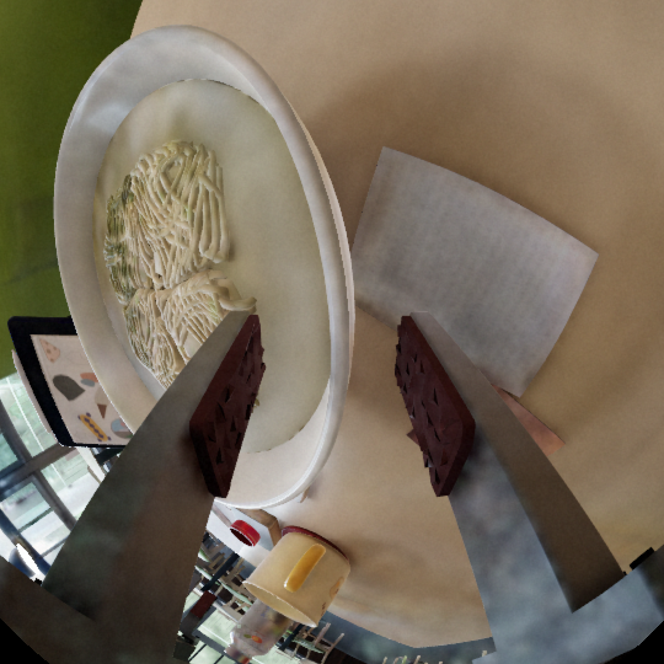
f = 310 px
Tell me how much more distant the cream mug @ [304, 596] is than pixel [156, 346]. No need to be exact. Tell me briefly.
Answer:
Close to 9 centimetres.
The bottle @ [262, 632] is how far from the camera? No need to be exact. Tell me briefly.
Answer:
28 centimetres.
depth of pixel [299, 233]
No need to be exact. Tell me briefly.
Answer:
It's about 8 centimetres away.
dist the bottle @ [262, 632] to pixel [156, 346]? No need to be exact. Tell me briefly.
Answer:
Best guess: 42 centimetres.
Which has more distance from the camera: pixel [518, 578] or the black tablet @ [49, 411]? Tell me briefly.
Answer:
The black tablet @ [49, 411] is further away.
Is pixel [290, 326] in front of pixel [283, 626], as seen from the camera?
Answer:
yes
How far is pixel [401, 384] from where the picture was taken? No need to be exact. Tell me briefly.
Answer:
Depth: 7 centimetres.
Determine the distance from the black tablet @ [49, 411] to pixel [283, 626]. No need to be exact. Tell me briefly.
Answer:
I'd say 45 centimetres.
